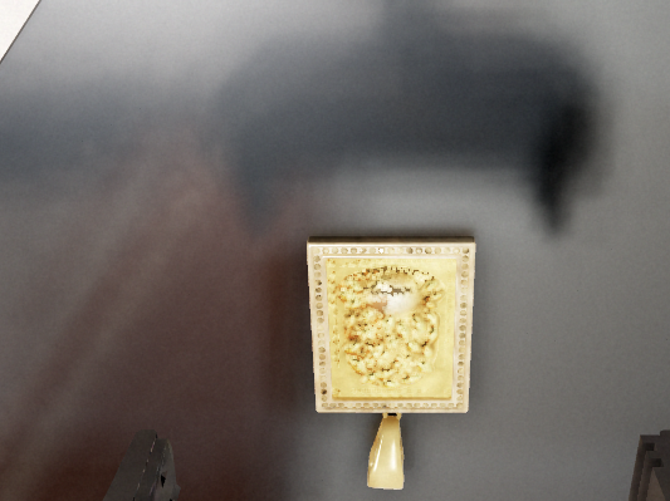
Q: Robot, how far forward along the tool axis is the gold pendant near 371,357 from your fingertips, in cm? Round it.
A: 5cm
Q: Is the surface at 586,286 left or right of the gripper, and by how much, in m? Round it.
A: right: 0.04m
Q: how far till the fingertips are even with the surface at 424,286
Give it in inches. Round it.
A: 2in
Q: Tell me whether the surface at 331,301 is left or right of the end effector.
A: left
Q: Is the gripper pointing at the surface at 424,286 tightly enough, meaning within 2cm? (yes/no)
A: yes
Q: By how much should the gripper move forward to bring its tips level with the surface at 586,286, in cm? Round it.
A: 6cm
